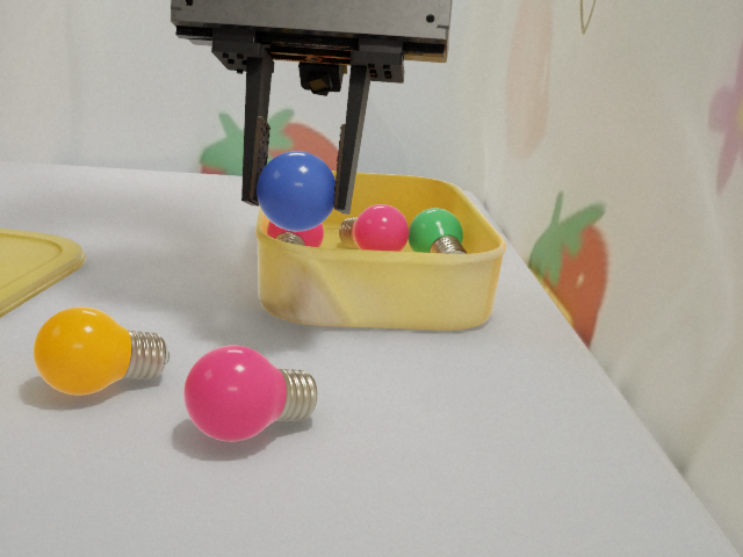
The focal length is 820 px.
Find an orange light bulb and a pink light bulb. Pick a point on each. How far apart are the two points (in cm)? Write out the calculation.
Orange light bulb: at (102, 356), depth ≈ 39.0 cm
Pink light bulb: at (246, 404), depth ≈ 35.5 cm
Offset in the image plane ≈ 7.6 cm
Depth offset = 39.0 − 35.5 = 3.5 cm
Total distance = √(offset in the image plane² + depth offset²) = √(7.6² + 3.5²) = 8.4 cm
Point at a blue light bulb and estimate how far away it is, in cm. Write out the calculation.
Location: (296, 182)
Edge pixels: (296, 150), (296, 230)
Size in pixels = 230 − 150 = 80 px
Actual size ≈ 4.3 cm
Distance from the camera = focal length × actual size ÷ size in pixels = 820 × 4.3 ÷ 80 = 44.1 cm
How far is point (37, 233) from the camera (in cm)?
63.0
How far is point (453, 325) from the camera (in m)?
0.520
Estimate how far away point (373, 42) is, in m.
0.430
